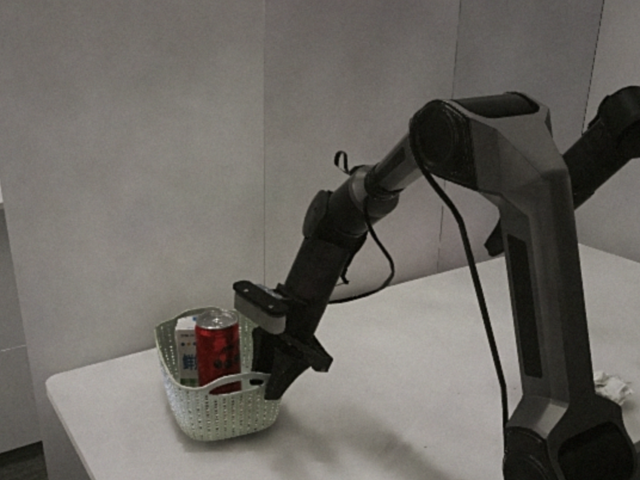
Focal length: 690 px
Distance (point [574, 134], point [231, 188]) (centimetres) ... 84.2
point [231, 188] camera range (centimetres) ... 111.7
camera range to point [574, 134] (centimetres) ... 155.3
farther of point [394, 110] and point [296, 387] ... point [394, 110]
direct distance point [93, 106]–point [533, 235] (centimetres) ... 67.0
range to point [533, 235] (centimetres) ... 53.2
distance from camera to point [552, 13] (centimetres) ... 140.5
